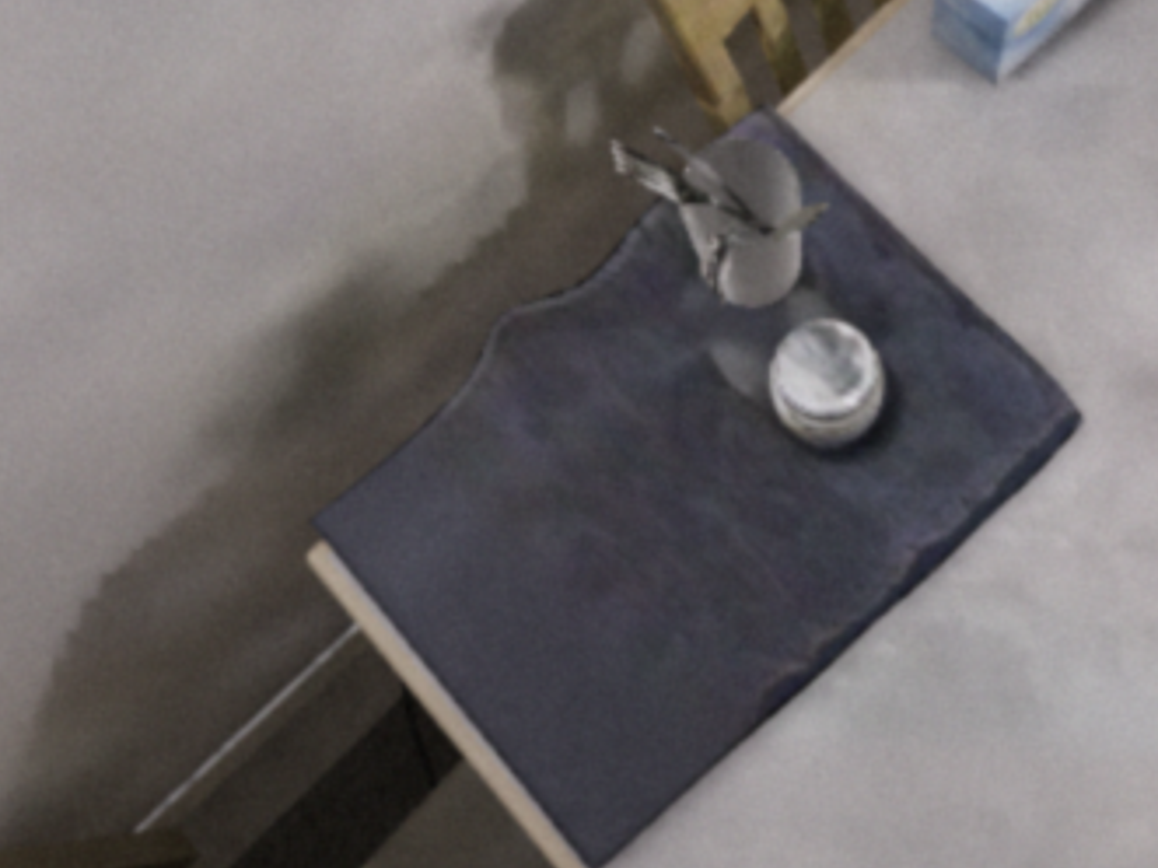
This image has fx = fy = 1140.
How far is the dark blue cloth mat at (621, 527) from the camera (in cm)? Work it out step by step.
Real size ≈ 42.7 cm
Endpoints: (444, 685), (926, 258)
Apparent size = √((926 − 444)² + (685 − 258)²) = 644 px
Depth = focal length × real size / apparent size = 1140 × 42.7 / 644 = 75.6 cm
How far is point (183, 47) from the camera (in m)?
0.658
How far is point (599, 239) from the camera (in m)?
1.201
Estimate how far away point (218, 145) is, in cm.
72.8
